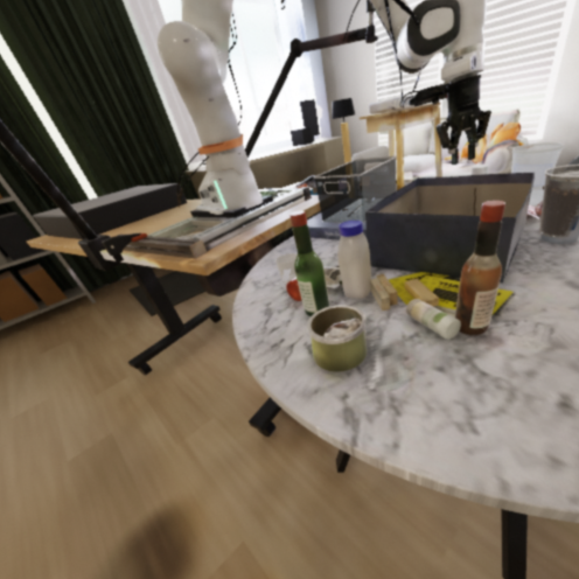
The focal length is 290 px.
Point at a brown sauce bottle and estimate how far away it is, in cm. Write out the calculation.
Pixel: (482, 300)
Edges: (467, 334), (498, 201)
Size in pixels = √((498 − 467)² + (334 − 201)²) = 137 px
Physical size ≈ 17.8 cm
Depth = focal length × physical size / size in pixels = 290 × 17.8 / 137 = 37.7 cm
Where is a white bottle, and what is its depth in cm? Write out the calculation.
Pixel: (356, 269)
Edges: (351, 236), (359, 298)
Size in pixels = √((359 − 351)² + (298 − 236)²) = 63 px
Physical size ≈ 11.5 cm
Depth = focal length × physical size / size in pixels = 290 × 11.5 / 63 = 52.9 cm
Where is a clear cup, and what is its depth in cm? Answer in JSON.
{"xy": [573, 181], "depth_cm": 52.4}
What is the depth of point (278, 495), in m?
1.02
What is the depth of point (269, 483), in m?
1.05
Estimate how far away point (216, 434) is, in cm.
126.2
